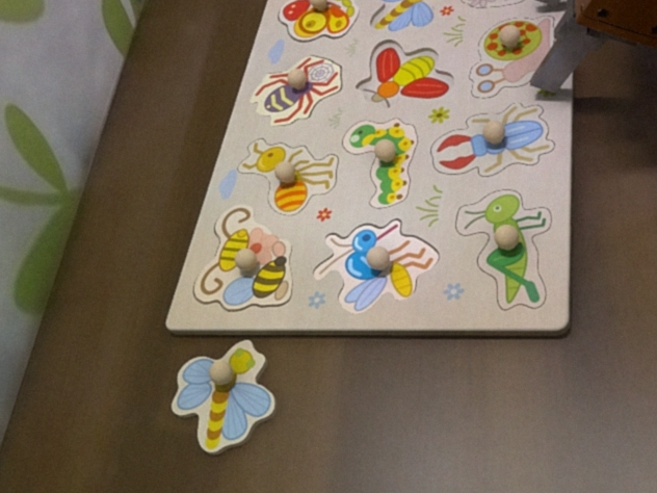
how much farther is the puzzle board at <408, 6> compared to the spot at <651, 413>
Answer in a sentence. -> The range offset of the puzzle board at <408, 6> beyond the spot at <651, 413> is 7.9 inches.
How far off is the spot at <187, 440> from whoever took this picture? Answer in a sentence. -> The spot at <187, 440> sits 17.6 inches from the camera.
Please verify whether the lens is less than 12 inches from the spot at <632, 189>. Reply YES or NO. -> NO.
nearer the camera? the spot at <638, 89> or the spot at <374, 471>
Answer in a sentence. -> Out of the spot at <638, 89> and the spot at <374, 471>, closest to the camera is the spot at <374, 471>.
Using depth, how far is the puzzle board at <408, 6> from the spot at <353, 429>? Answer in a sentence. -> Measured point to point, the puzzle board at <408, 6> and the spot at <353, 429> are 11.9 inches apart.
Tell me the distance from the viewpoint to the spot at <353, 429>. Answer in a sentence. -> The depth of the spot at <353, 429> is 16.5 inches.
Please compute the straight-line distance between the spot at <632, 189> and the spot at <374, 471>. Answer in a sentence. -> The segment joining the spot at <632, 189> and the spot at <374, 471> has a length of 7.7 inches.
